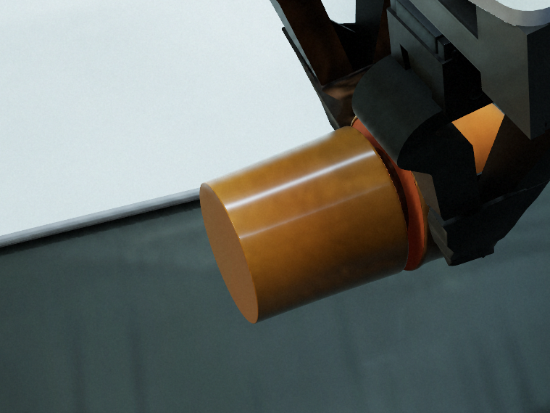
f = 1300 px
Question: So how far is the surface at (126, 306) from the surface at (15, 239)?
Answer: ~46 mm

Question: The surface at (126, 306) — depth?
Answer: ~421 mm

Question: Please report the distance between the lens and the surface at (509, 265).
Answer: ~423 mm

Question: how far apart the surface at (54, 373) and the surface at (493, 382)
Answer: ~136 mm

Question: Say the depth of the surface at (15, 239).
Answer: ~434 mm

